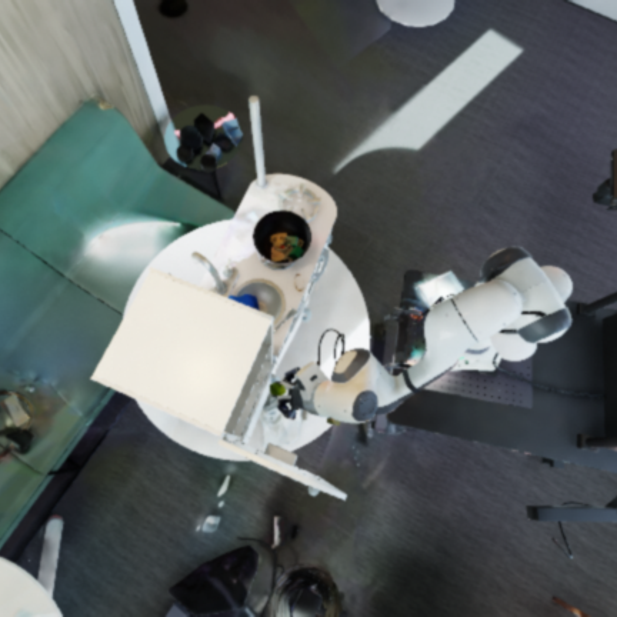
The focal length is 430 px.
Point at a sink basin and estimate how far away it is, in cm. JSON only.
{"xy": [263, 289], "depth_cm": 132.2}
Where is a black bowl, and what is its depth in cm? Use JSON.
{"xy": [297, 227], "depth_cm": 129.7}
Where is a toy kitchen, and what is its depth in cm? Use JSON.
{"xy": [166, 326], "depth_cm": 86.3}
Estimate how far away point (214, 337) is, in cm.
85.5
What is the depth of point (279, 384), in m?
1.19
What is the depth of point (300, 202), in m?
1.38
